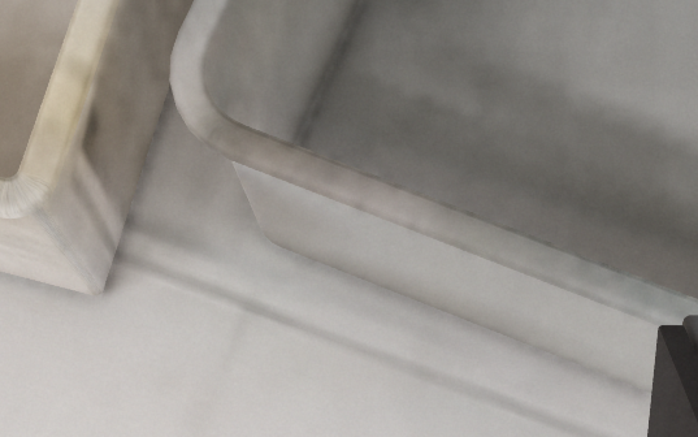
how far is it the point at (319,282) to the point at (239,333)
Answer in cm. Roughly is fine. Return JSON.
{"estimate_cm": 6}
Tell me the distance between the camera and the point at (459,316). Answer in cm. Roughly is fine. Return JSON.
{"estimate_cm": 94}
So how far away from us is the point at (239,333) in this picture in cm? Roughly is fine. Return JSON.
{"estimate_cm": 95}
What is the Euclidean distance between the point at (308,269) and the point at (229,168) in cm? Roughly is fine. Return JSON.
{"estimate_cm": 9}
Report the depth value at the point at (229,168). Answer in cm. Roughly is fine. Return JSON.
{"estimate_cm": 98}
